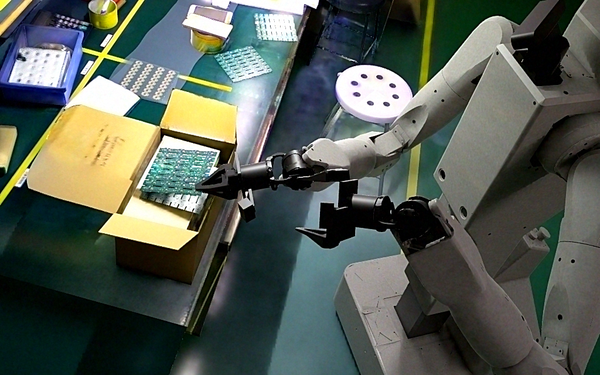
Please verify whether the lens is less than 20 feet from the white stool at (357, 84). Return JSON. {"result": true}
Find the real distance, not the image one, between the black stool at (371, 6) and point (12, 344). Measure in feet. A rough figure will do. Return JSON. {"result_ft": 7}
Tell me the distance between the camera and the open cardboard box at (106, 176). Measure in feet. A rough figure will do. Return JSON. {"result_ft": 4}
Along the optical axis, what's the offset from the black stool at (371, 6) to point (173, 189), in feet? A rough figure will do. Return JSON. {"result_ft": -5}
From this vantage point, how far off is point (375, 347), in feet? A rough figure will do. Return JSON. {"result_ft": 7}
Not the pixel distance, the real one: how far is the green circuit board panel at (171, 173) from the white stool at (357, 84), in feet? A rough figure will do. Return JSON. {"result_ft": 4}
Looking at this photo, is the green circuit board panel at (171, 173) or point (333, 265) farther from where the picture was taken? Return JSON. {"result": "point (333, 265)"}
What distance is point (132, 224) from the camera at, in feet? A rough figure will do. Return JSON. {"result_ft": 4}
